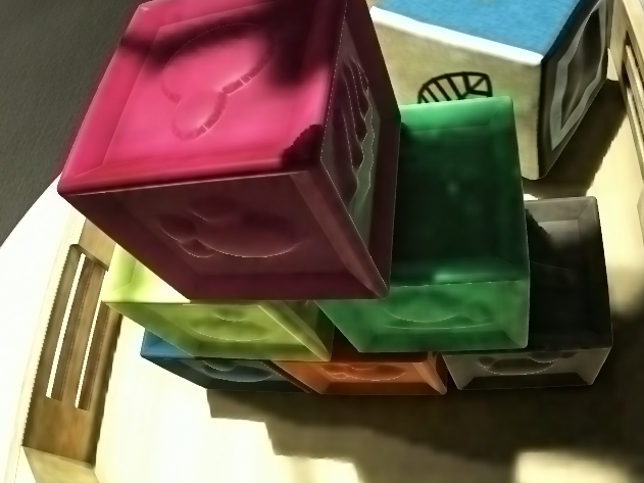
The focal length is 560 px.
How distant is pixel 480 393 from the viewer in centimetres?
21.0

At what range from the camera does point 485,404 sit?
0.207 m

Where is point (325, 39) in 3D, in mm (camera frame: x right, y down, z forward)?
(0, -35, 94)

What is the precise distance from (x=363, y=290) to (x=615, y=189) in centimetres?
16.5

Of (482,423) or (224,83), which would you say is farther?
(482,423)

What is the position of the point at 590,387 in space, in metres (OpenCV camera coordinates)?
(0.103, 0.057, 0.196)

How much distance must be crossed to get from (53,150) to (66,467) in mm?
1653

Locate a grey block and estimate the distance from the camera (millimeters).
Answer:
[562,356], 173 millimeters

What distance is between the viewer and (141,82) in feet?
0.365

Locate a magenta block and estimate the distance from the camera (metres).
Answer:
(266, 178), 0.093 metres

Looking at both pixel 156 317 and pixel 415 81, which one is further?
pixel 415 81

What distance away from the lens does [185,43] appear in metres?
0.113

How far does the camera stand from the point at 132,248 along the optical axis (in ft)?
0.387

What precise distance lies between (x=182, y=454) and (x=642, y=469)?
0.194 m

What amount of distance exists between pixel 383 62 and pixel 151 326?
0.106m

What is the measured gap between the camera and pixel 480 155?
0.140 metres

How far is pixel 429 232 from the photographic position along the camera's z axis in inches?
5.28

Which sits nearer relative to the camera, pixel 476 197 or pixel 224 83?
pixel 224 83

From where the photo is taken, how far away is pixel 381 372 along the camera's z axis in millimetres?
195
